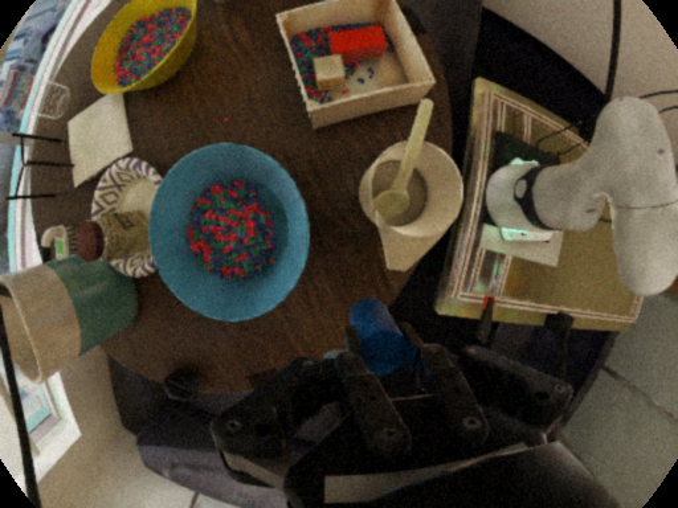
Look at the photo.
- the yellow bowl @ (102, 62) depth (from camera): 21 cm
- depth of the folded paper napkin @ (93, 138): 27 cm
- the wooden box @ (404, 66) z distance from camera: 26 cm
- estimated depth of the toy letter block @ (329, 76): 24 cm
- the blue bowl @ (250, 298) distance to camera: 28 cm
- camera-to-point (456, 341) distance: 147 cm
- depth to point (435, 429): 7 cm
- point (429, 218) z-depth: 25 cm
